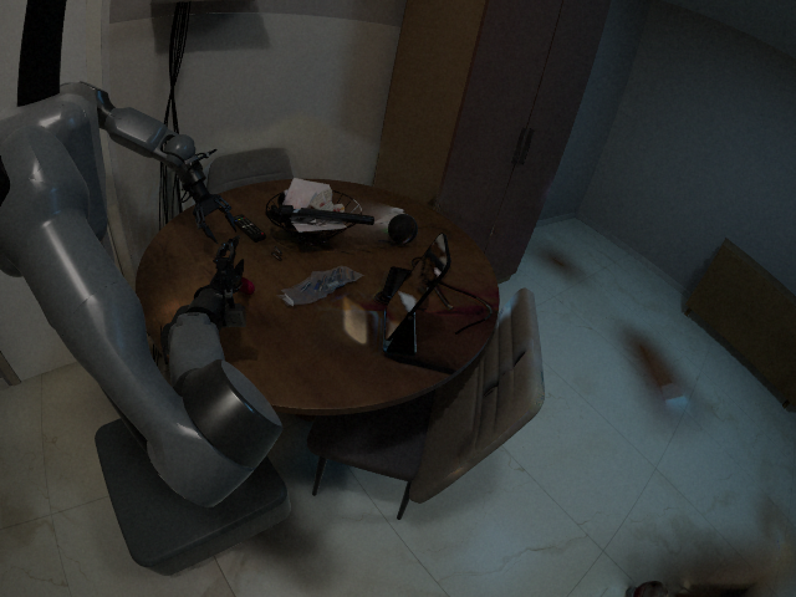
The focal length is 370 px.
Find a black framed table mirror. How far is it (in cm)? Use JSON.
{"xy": [396, 326], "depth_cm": 82.7}
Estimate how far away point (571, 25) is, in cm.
136.1
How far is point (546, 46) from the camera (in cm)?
137.4
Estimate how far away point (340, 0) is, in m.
1.22
